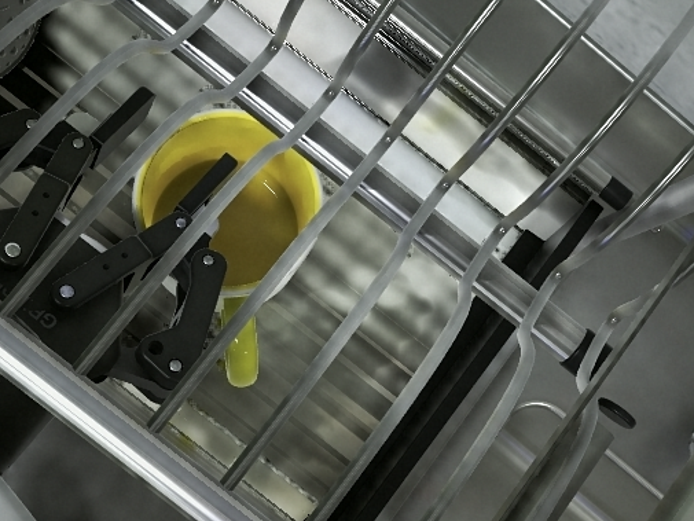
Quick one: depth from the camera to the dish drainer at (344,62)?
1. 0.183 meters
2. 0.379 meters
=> 2.
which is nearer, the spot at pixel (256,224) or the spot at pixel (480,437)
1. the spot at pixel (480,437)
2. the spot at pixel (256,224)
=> 1.
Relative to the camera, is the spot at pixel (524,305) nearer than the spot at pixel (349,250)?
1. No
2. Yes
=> 2.
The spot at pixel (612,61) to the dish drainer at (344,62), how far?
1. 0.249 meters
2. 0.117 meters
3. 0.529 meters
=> 1.
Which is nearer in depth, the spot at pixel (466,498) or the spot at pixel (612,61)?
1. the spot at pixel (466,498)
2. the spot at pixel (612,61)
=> 2.
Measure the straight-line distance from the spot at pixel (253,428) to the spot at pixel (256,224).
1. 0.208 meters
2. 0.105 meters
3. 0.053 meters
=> 2.
